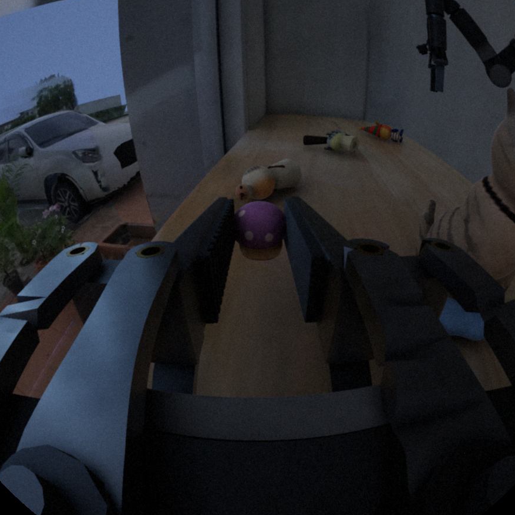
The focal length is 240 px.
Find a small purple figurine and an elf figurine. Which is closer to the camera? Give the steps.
Small purple figurine: pixel (268, 235), depth ≈ 9.7 cm
Elf figurine: pixel (380, 131), depth ≈ 43.7 cm
Comparison: 9.7 < 43.7
Answer: small purple figurine
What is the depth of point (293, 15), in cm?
50.9
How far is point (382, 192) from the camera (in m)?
0.229
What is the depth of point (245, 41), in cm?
37.0
